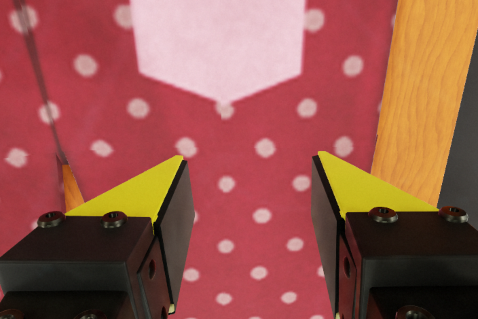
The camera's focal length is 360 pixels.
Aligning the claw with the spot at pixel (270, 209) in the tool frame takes 9 mm to the right and 46 mm down.
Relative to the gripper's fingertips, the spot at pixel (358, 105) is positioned 47 mm to the right, 6 mm up and 66 mm forward.
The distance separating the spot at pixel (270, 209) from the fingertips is 79 mm.
